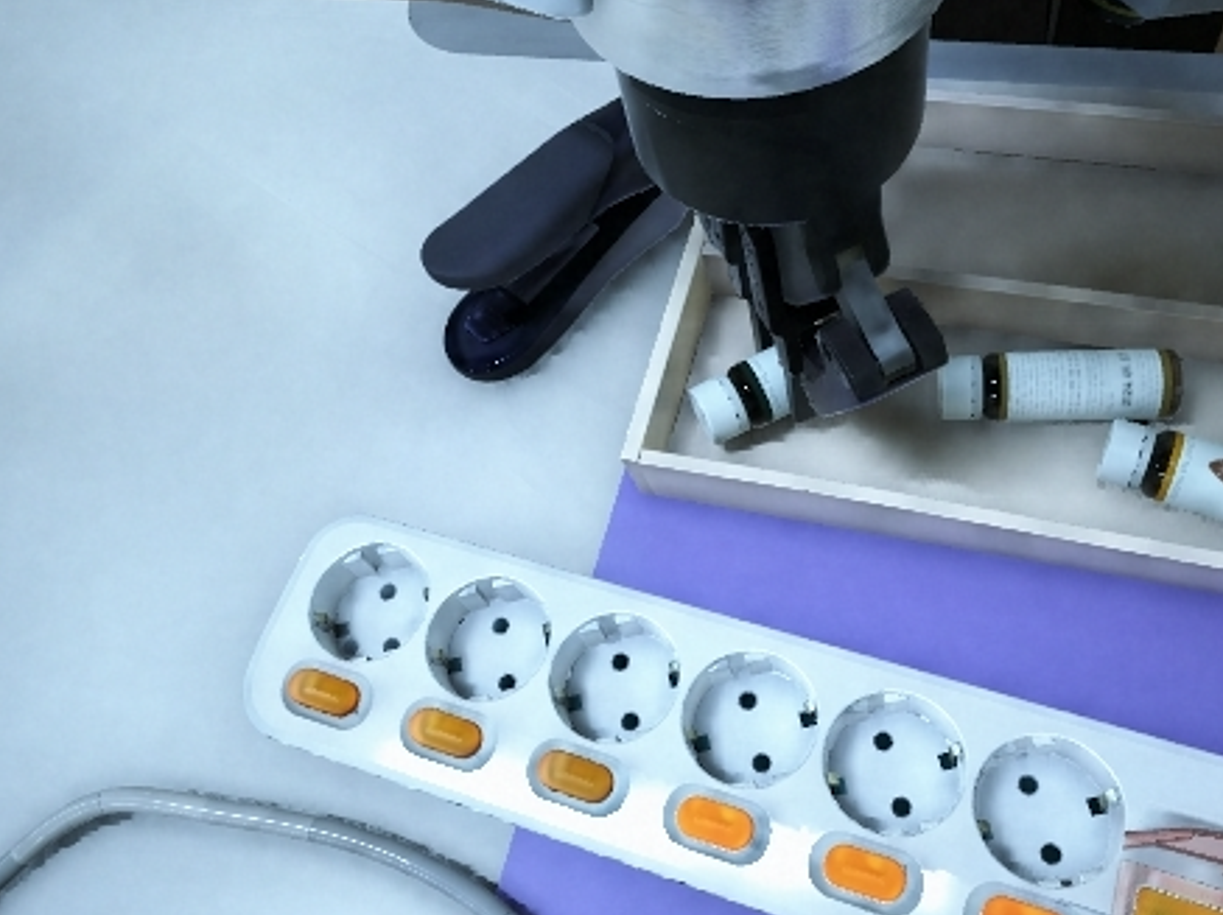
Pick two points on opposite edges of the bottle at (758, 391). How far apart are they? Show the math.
Physical span ≈ 2.4 cm
Edge pixels: (744, 360), (773, 422)
Span in pixels = sqrt((773 - 744)^2 + (422 - 360)^2) = 68 px
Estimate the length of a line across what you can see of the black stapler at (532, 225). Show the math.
Physical span ≈ 6.2 cm
Edge pixels: (495, 179), (592, 301)
Span in pixels = sqrt((592 - 495)^2 + (301 - 179)^2) = 156 px
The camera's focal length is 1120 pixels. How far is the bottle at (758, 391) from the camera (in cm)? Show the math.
Distance from the camera = focal length * physical span / span in pixels = 1120 * 2.4 / 68 = 39.5 cm
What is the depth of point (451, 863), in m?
0.355
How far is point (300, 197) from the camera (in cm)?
50.0
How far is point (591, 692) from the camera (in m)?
0.349
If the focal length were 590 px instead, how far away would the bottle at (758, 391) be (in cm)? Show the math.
Distance from the camera = focal length * physical span / span in pixels = 590 * 2.4 / 68 = 20.8 cm
